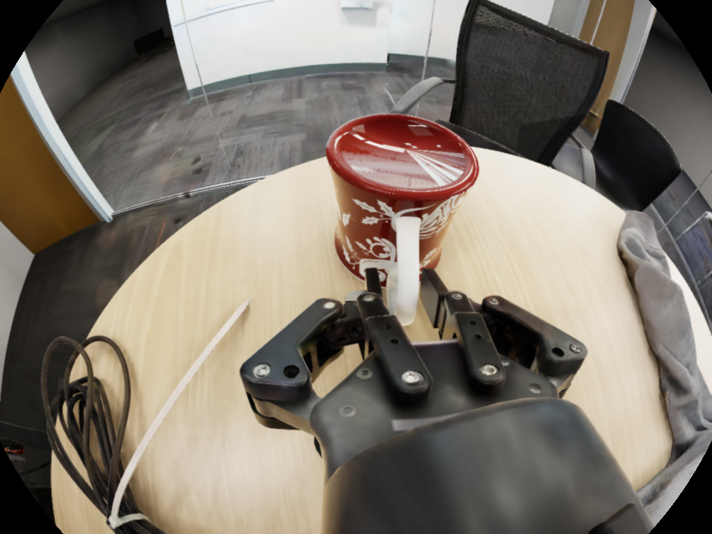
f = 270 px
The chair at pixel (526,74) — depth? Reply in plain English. Looks like 57.9 cm.
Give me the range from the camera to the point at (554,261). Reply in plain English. Around 21.9 cm.
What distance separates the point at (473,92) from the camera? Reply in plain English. 71.5 cm.
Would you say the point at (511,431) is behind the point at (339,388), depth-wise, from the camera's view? no
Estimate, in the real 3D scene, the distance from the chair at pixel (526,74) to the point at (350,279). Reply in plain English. Looks like 88.3 cm.
